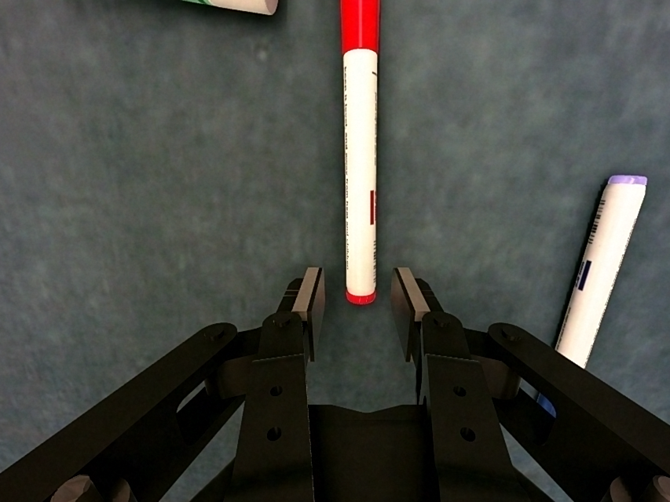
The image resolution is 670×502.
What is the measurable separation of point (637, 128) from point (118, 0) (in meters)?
0.24

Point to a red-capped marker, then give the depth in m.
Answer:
[357, 118], 0.117 m

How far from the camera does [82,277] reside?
0.16 metres

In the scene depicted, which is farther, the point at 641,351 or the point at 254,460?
the point at 641,351

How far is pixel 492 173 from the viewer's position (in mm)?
133

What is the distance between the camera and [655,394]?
158 mm

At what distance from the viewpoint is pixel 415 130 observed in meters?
0.13

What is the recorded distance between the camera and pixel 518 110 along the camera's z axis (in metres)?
0.12

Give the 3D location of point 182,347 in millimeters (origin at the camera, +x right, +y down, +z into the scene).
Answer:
(-41, 26, 78)

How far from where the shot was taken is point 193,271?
6.21 inches

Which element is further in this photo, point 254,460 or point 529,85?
point 529,85

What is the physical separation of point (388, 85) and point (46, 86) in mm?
161

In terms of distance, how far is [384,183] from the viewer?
13.8 cm

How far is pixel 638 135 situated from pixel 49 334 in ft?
1.10

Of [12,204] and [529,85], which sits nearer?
[529,85]

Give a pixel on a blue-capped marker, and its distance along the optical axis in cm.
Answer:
[624,212], 12.0 cm

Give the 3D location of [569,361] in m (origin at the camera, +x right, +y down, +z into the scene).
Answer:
(0.060, 0.028, 0.067)

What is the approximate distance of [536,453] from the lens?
67 mm

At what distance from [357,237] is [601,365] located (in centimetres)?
16.8
